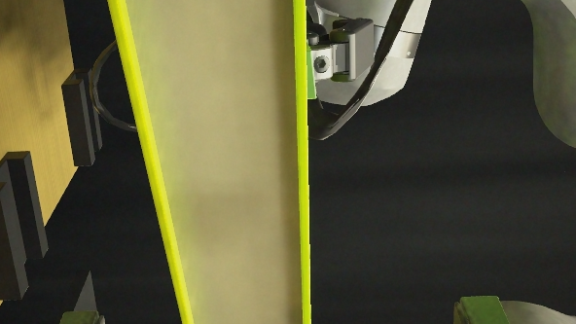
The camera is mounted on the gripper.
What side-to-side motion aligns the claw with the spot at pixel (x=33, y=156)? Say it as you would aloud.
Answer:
left seventeen centimetres
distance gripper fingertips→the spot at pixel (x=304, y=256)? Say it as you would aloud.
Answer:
four centimetres
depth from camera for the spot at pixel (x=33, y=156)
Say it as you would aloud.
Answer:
fifty-two centimetres
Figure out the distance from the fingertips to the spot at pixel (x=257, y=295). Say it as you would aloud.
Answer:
six centimetres
